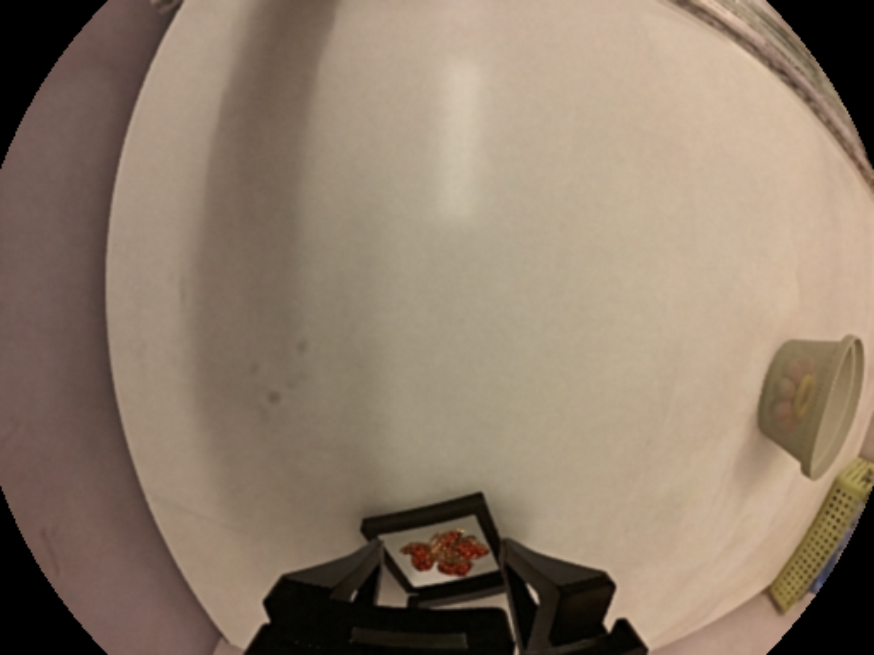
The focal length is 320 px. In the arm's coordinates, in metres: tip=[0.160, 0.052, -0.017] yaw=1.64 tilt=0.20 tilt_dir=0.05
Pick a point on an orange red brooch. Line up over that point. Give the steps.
Orange red brooch: pixel (444, 550)
Where the gripper would land: (441, 544)
Offset right in the picture ~ 0.002 m
Offset up in the picture ~ -0.004 m
Picture right, in the arm's axes = (cos(yaw), sin(yaw)) = (cos(1.64), sin(1.64)) = (-0.069, 0.998)
Picture up, in the arm's axes = (-sin(yaw), cos(yaw)) = (-0.998, -0.069)
Move = offset right * picture right + offset up * picture up = 0.002 * (-0.069, 0.998) + (-0.004) * (-0.998, -0.069) = (0.004, 0.002) m
Goal = tip + move = (0.160, 0.052) + (0.004, 0.002) = (0.164, 0.054) m
Distance to move = sqrt(0.004**2 + 0.002**2) = 0.004 m
Lined up already (within 0.02 m)? 0.004 < 0.02, so yes
